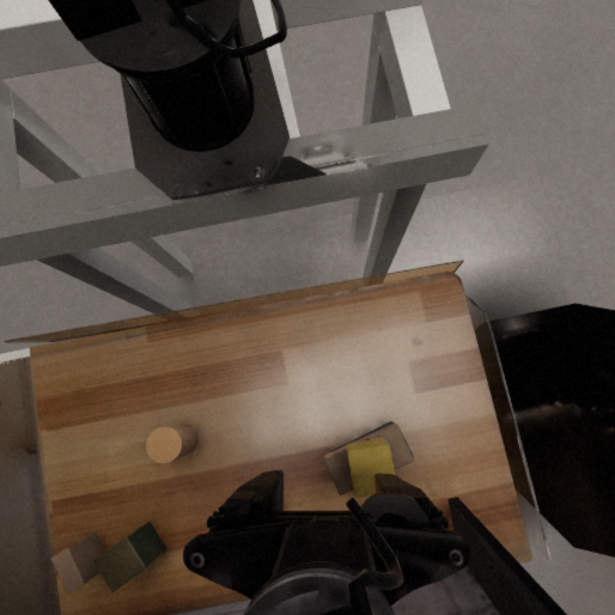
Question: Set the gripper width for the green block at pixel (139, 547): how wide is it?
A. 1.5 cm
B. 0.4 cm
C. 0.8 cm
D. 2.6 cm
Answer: D. 2.6 cm

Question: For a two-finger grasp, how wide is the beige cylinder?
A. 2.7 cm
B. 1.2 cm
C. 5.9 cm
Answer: A. 2.7 cm

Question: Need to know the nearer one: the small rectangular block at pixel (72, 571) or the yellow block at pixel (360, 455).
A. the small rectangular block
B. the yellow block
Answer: B. the yellow block

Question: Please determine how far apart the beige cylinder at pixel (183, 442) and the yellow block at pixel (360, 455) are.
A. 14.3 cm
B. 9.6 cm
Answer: A. 14.3 cm

